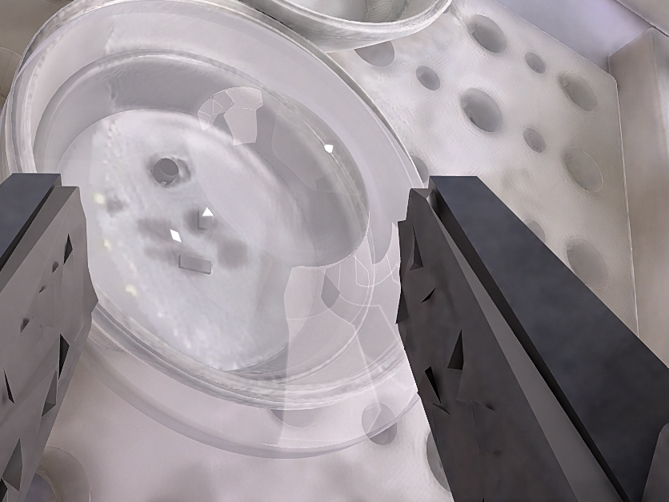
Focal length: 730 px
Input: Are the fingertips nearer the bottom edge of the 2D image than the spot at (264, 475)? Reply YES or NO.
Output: NO
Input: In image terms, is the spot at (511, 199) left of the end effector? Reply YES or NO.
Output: NO
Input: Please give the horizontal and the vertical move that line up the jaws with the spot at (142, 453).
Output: Left 3.4 cm, down 12.6 cm
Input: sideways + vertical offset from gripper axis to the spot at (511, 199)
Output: Right 12.6 cm, down 10.6 cm
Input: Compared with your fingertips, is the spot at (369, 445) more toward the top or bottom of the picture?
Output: Bottom
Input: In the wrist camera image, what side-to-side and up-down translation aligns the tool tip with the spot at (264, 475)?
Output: Right 0.3 cm, down 14.2 cm
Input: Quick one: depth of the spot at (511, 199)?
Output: 35.8 cm
